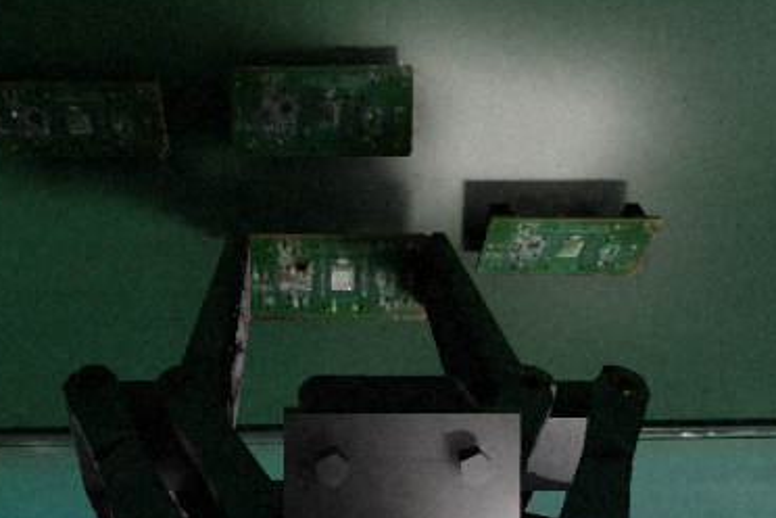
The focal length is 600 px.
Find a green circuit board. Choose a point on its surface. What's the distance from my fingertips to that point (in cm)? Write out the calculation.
Where the fingertips would meet: at (335, 254), depth ≈ 20.3 cm
Green circuit board: at (305, 287), depth ≈ 19.1 cm
Forward = object depth − fingertip depth = 19.1 − 20.3 = -1.2 cm
Right of the fingertips ≈ -1.0 cm
Down from the fingertips ≈ 0.9 cm
Distance = √(forward² + right² + down²) = √((-1.2)² + (-1.0)² + 0.9²) = 1.8 cm
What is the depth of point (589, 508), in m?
0.100
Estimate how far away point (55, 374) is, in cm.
24.8
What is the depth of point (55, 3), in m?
0.187
